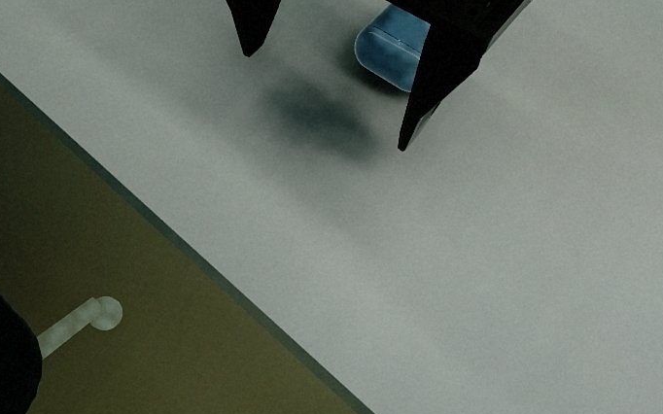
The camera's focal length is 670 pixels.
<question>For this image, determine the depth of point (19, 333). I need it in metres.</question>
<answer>0.597 m</answer>
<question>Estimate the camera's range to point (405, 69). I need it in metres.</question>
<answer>0.321 m</answer>
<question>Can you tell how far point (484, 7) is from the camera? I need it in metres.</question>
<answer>0.226 m</answer>
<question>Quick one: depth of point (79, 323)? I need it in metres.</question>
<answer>0.973 m</answer>
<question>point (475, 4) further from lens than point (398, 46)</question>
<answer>no</answer>
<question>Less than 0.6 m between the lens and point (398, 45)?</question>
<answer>yes</answer>
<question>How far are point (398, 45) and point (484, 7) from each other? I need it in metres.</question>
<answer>0.101 m</answer>
